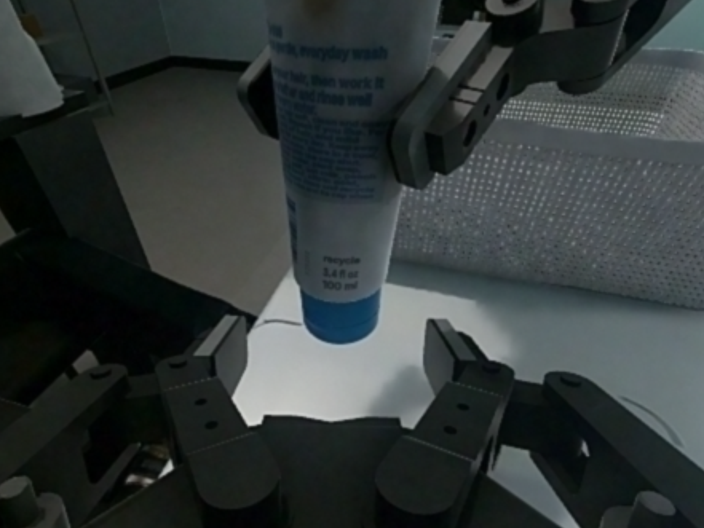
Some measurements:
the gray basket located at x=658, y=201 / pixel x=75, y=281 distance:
71.8 cm
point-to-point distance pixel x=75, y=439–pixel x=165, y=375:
2.4 cm
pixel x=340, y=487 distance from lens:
6.4 cm
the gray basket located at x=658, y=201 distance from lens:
26.8 cm
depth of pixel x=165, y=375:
9.6 cm
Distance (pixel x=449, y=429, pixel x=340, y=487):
2.3 cm
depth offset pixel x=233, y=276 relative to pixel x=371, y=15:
140.9 cm
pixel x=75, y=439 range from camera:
7.7 cm
